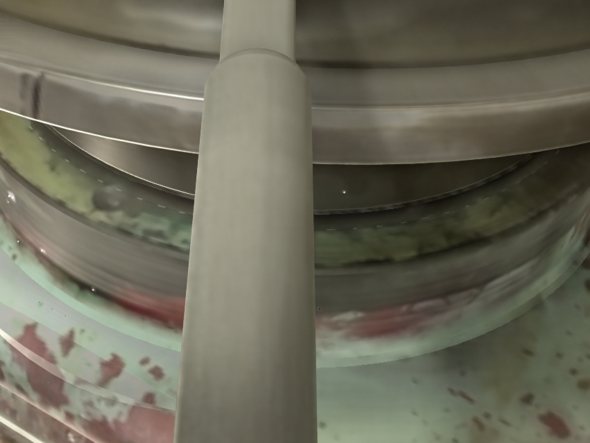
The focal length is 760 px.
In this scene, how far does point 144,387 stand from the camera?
0.986 feet

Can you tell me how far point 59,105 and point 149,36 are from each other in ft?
0.090

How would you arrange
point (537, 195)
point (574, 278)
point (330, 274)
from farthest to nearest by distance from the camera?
point (574, 278) > point (537, 195) > point (330, 274)

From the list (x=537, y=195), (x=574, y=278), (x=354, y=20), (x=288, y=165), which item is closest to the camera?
(x=288, y=165)

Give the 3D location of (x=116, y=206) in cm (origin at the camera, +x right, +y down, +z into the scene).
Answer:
(-6.9, -0.6, 29.6)

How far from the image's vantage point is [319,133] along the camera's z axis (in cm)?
17.9

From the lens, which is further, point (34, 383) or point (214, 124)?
point (34, 383)

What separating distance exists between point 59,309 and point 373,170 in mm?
147

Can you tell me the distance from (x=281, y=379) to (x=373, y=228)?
0.207 m

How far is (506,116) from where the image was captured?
182 millimetres

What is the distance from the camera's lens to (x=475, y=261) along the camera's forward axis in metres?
0.297

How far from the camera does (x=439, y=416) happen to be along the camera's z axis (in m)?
0.295

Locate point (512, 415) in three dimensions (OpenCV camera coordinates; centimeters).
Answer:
(8.4, 7.5, 29.7)

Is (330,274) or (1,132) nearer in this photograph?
(330,274)

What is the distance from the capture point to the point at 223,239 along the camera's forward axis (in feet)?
0.329

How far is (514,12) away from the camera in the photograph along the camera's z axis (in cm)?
18.2

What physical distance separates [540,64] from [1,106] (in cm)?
13.6

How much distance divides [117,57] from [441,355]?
0.627ft

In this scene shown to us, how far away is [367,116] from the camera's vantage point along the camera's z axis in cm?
17.6

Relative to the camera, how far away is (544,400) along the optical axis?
0.991ft

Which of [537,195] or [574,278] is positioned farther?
[574,278]

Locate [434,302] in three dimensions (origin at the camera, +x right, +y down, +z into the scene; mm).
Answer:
(55, 32, 305)

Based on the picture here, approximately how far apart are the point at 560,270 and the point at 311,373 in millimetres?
278
